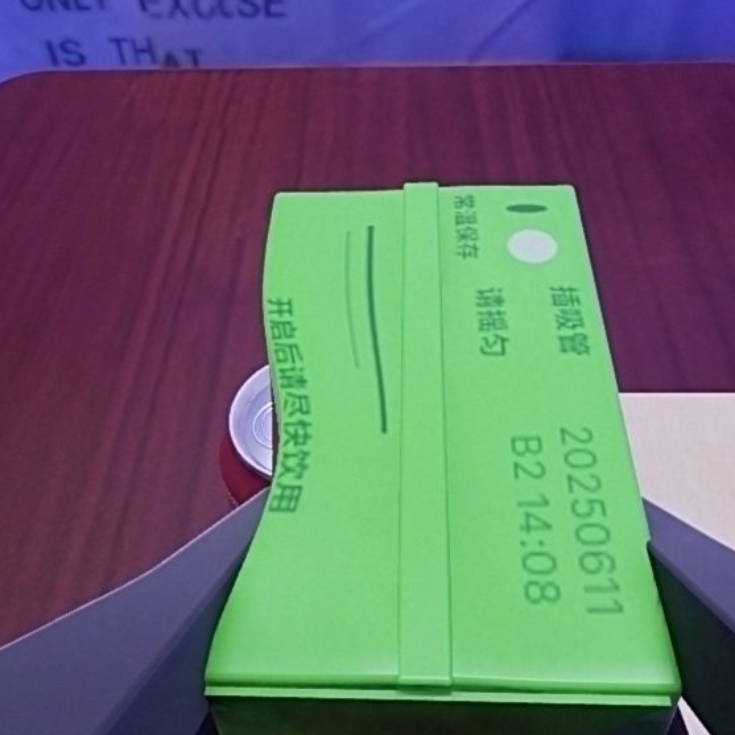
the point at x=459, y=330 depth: 3.8 in
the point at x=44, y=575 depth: 15.8 in
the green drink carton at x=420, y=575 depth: 3.0 in
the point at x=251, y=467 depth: 11.6 in
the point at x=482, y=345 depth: 3.7 in
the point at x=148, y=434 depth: 17.7 in
